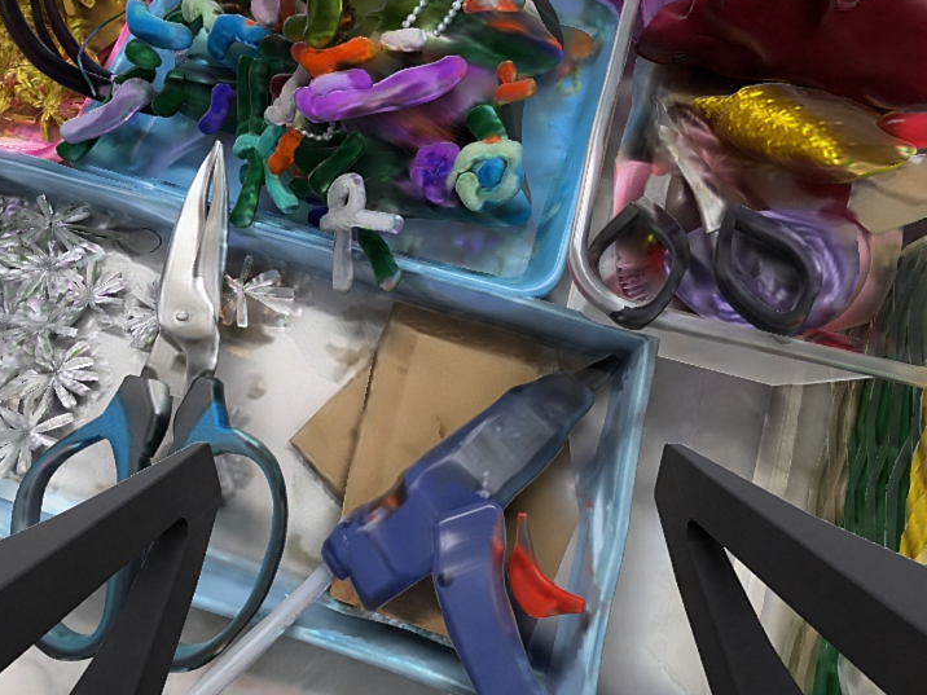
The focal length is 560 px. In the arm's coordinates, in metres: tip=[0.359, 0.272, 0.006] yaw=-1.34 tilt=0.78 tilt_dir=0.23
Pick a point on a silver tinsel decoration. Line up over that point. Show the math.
Silver tinsel decoration: at (82, 295)
Spot straight below the gripper: (437, 479)
Gap right in the picture ≈ -0.159 m
Gap up in the picture ≈ 0.079 m
Picture right, in the arm's axes = (cos(yaw), sin(yaw)) = (cos(-1.34), sin(-1.34)) = (0.229, -0.973)
Picture up, in the arm's axes = (-sin(yaw), cos(yaw)) = (0.973, 0.229)
Move = gap right * picture right + gap up * picture up = -0.159 * (0.229, -0.973) + 0.079 * (0.973, 0.229) = (0.040, 0.173) m
Target = tip + move = (0.359, 0.272) + (0.040, 0.173) = (0.399, 0.445) m
Distance to move = sqrt(0.040^2 + 0.173^2) = 0.178 m
Lined up before the move (within 0.02 m)? 0.178 >= 0.02, so no
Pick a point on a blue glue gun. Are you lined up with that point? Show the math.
Blue glue gun: at (442, 519)
Spot straight below the gripper: (437, 479)
Gap right in the picture ≈ 0.001 m
Gap up in the picture ≈ -0.013 m
Picture right, in the arm's axes = (cos(yaw), sin(yaw)) = (cos(-1.34), sin(-1.34)) = (0.229, -0.973)
Picture up, in the arm's axes = (-sin(yaw), cos(yaw)) = (0.973, 0.229)
Move = gap right * picture right + gap up * picture up = 0.001 * (0.229, -0.973) + (-0.013) * (0.973, 0.229) = (-0.012, -0.004) m
Target = tip + move = (0.359, 0.272) + (-0.012, -0.004) = (0.347, 0.268) m
Distance to move = sqrt((-0.012)^2 + (-0.004)^2) = 0.013 m
Lined up (within 0.02 m)? 0.013 < 0.02, so yes
